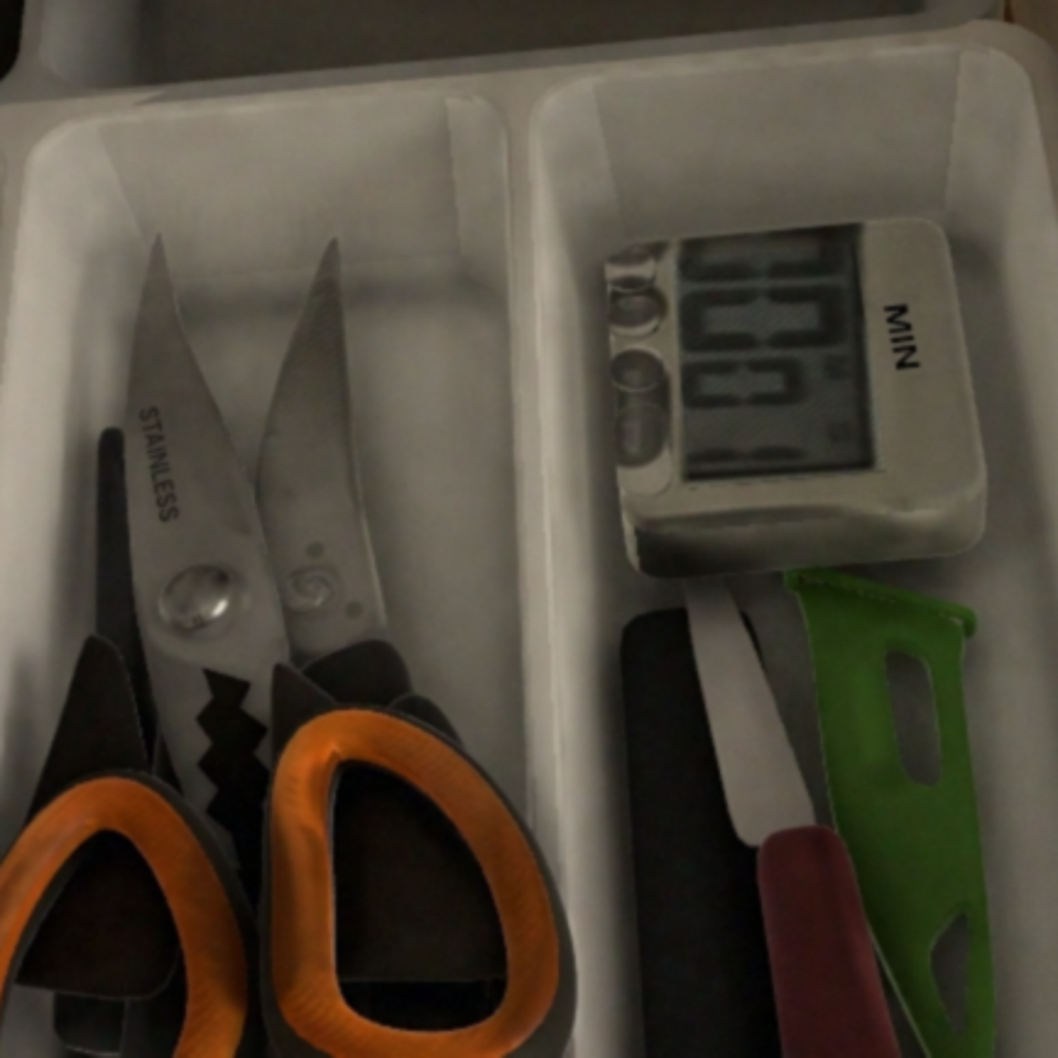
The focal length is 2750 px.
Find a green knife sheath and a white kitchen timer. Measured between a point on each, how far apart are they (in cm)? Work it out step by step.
Green knife sheath: pixel (909, 858), depth ≈ 45.1 cm
White kitchen timer: pixel (765, 344), depth ≈ 49.3 cm
Difference in the image plane ≈ 9.0 cm
Depth difference = 49.3 - 45.1 = 4.2 cm
Distance = √(difference in the image plane² + depth difference²) = √(9.0² + 4.2²) = 9.9 cm
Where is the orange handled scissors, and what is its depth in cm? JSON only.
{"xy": [334, 806], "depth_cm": 42.1}
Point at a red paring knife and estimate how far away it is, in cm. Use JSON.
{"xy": [836, 1005], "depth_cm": 42.0}
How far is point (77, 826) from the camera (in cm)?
41.4
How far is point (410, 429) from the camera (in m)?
0.521
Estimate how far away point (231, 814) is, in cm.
43.3
